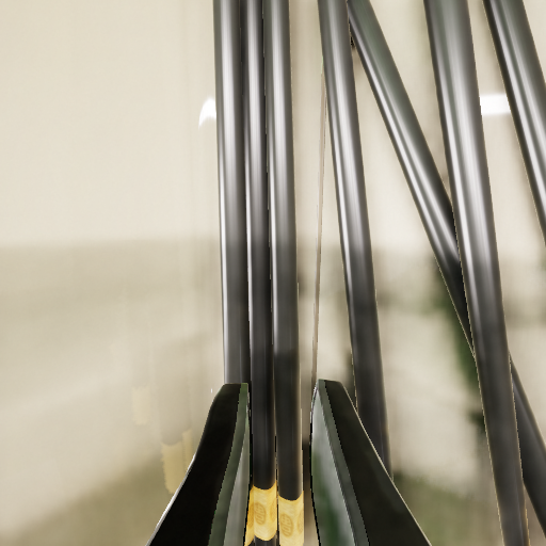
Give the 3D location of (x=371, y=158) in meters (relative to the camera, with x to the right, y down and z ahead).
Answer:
(0.022, -0.026, 0.093)

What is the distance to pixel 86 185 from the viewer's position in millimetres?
89

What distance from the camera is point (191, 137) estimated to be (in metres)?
0.108

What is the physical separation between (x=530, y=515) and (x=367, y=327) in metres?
0.058

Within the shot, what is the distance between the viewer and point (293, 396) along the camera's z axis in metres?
0.111

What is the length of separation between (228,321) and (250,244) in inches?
0.80

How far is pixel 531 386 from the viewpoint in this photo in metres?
0.089

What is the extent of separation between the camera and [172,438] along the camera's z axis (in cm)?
12.3

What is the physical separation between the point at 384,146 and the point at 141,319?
0.237 ft

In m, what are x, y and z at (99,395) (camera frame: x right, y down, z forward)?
(-0.042, 0.030, 0.101)

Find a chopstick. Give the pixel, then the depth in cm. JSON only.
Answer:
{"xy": [274, 61], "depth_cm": 8.8}

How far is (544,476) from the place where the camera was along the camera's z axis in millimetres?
86

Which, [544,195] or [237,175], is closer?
[544,195]

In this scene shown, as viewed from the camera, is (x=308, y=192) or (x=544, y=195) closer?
(x=544, y=195)

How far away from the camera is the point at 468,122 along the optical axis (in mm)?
72

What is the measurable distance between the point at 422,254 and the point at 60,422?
0.091 metres

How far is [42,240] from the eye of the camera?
0.276 feet
